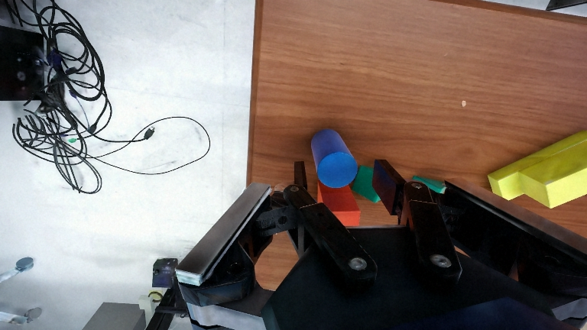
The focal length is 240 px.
farther target (the long yellow block at column 510, row 180, the blue cylinder at column 327, row 146) = long yellow block
the spot at column 580, row 150 depth (from camera) (inches) = 8.3
camera-to-spot at column 293, row 96 distance (inches) = 8.4
nearer to lens (the spot at column 419, row 28 / the spot at column 259, row 179) = spot at column 419, row 28
the spot at column 501, row 7 z distance from camera (inches) = 7.4
3D distance between the long yellow block at column 510, row 180 and the spot at column 325, row 169 (inches) = 7.7
